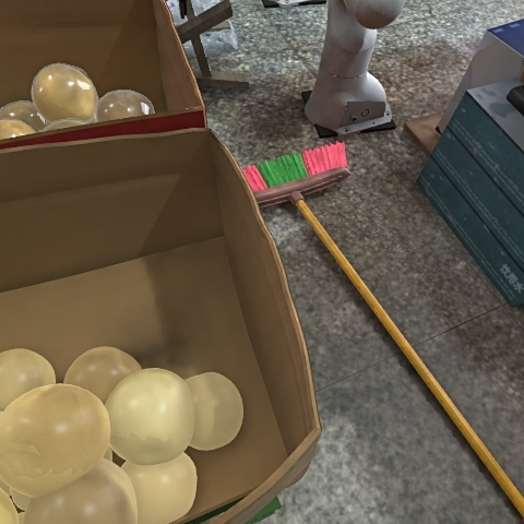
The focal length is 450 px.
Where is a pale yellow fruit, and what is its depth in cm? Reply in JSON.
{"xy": [68, 431], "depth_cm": 33.4}
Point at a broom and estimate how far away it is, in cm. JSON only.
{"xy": [286, 176], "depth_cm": 98.6}
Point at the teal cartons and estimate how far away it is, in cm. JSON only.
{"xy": [515, 239], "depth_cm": 83.2}
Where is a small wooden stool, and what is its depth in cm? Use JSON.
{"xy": [193, 28], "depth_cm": 105.0}
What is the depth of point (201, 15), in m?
1.048
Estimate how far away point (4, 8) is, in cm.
59.4
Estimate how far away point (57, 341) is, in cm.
52.2
